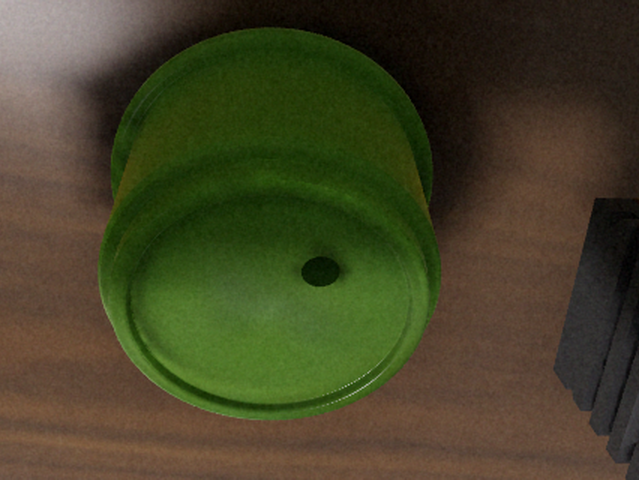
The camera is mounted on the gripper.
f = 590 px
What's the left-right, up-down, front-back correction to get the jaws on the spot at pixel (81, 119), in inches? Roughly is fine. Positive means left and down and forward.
1, -1, 1
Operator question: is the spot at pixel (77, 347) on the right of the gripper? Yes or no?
No.
